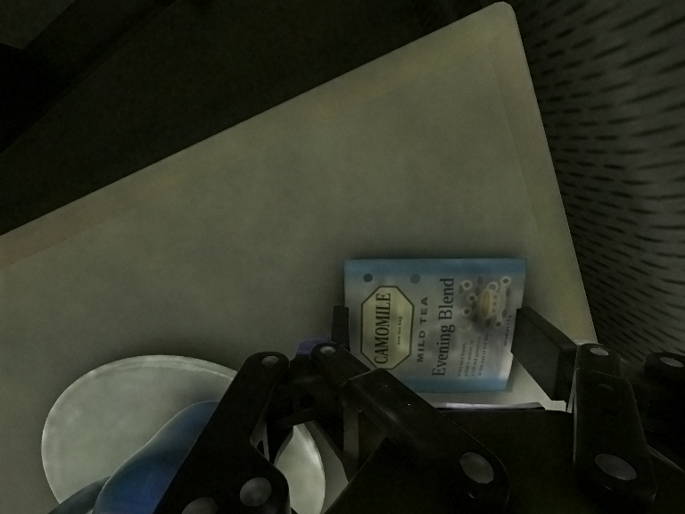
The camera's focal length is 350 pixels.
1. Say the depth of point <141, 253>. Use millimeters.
Approximately 157 mm.
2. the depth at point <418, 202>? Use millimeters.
Estimated at 150 mm.
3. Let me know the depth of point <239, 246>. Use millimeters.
156 mm, roughly.
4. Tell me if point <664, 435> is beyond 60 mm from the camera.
yep
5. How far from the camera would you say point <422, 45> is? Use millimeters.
Somewhere near 134 mm.
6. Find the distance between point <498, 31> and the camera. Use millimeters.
Around 133 mm.
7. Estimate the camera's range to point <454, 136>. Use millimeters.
I'd say 143 mm.
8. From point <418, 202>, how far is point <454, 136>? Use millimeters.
The distance is about 30 mm.
